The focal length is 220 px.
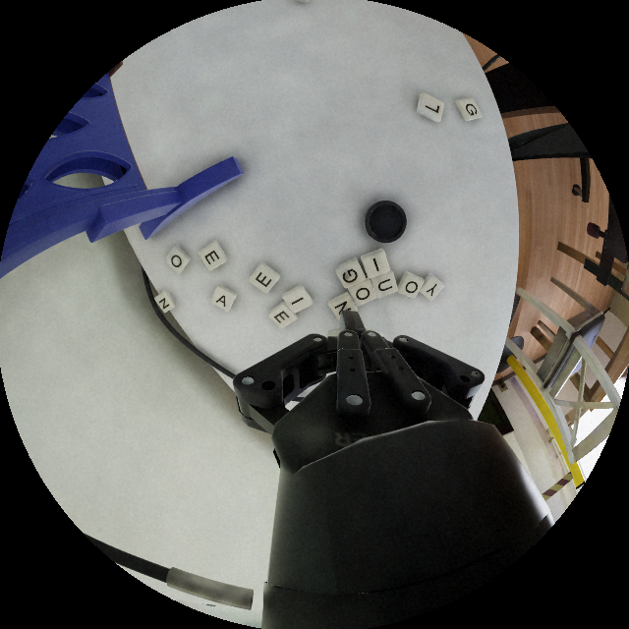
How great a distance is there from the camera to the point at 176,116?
9.3 centimetres

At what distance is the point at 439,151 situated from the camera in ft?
0.367

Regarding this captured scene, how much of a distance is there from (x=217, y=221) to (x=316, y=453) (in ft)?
0.525

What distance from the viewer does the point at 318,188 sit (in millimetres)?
134

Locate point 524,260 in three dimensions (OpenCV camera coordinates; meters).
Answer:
(1.072, -0.274, 0.733)

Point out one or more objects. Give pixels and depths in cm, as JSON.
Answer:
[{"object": "black power cable", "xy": [152, 300], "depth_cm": 18.2}, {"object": "black disk", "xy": [383, 213], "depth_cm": 13.9}, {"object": "blue board", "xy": [104, 218], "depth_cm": 5.6}]

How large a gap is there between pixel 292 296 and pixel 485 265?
7.12 inches

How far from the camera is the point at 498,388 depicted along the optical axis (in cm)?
117.7

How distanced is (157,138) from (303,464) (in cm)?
22.4

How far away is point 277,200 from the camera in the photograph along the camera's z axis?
0.454 ft

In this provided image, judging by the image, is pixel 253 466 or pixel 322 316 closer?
pixel 322 316

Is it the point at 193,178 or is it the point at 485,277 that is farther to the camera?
the point at 485,277

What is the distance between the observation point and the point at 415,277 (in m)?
0.163

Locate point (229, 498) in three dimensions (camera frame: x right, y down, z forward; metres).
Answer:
(-0.131, 0.284, 0.236)

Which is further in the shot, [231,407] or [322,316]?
[231,407]

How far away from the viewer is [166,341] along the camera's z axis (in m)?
0.242

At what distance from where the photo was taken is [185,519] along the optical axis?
0.148 m

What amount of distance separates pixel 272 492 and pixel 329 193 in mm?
513
